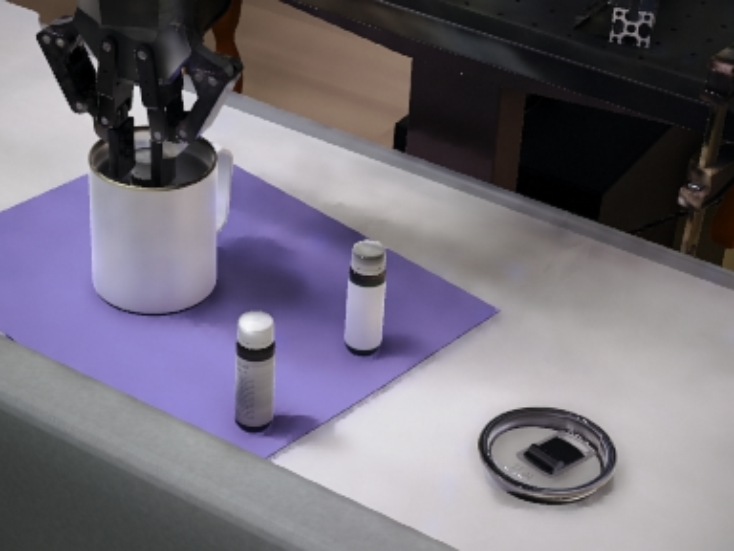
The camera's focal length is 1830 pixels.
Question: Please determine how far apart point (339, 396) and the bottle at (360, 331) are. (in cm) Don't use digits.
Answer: Five centimetres.

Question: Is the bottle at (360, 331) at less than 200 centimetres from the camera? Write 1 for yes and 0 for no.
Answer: 1

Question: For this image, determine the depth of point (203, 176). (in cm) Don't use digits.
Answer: One hundred nineteen centimetres.

